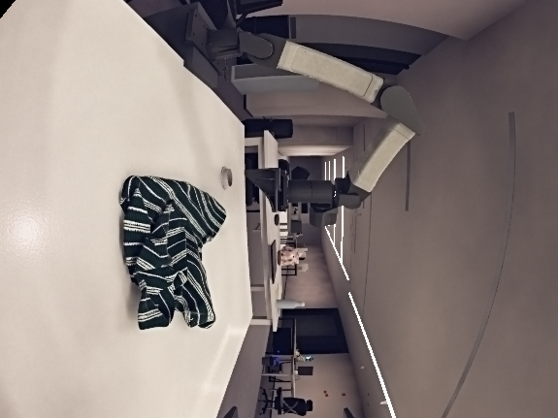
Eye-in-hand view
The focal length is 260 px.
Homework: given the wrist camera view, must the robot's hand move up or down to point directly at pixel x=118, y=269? up
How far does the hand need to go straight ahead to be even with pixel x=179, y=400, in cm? 17.4
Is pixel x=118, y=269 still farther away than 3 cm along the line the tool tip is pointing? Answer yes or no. Yes.
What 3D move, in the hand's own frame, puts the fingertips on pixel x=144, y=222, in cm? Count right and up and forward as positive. [-16.7, 15.2, 8.7]
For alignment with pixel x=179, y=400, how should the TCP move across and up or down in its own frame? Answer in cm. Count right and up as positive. [-17.9, -10.5]
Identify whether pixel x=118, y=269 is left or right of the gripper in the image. left
